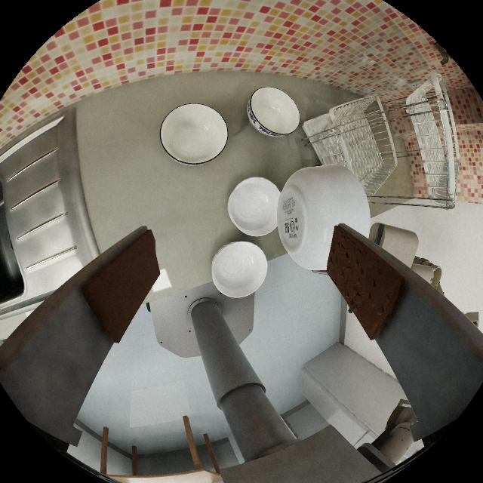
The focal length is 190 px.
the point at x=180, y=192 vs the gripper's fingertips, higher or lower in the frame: Higher
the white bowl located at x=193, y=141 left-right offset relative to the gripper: Left: 119 mm
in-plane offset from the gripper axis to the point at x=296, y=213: Right: 60 mm / down: 13 mm
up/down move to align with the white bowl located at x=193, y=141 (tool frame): Up: 103 mm
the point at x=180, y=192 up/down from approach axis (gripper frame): Down: 23 mm
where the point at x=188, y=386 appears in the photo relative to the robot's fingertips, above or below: Below
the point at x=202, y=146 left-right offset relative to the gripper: Left: 97 mm
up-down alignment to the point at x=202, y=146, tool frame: Up: 90 mm
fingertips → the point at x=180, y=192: 401 mm
